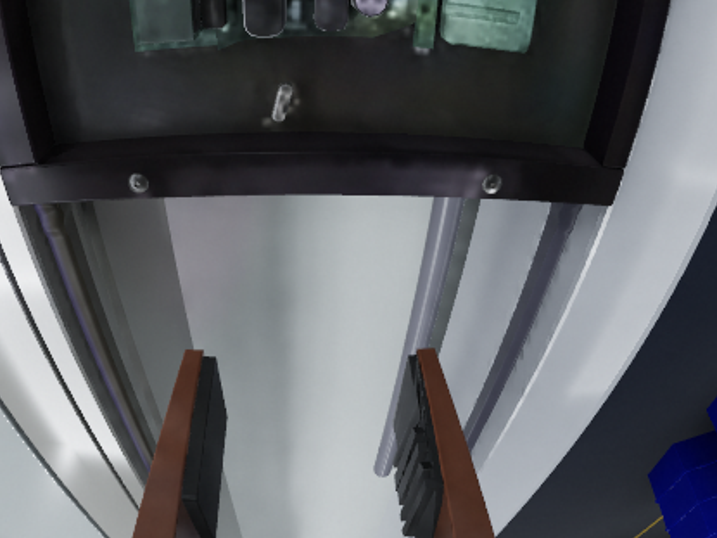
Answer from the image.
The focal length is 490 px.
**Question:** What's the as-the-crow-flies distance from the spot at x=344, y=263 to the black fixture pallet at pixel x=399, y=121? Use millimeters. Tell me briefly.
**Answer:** Roughly 177 millimeters in a straight line.

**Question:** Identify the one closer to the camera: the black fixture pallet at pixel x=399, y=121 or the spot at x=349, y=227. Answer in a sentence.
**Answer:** The black fixture pallet at pixel x=399, y=121 is closer to the camera.

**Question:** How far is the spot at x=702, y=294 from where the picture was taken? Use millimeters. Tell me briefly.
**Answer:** Around 1386 millimeters.

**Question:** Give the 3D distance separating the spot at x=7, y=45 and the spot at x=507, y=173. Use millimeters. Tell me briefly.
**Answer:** approx 125 millimeters

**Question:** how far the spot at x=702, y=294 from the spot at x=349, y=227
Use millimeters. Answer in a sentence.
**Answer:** It comes to 1611 millimeters.

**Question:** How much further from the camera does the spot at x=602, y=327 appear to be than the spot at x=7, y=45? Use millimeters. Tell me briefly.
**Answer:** Looks like 89 millimeters.

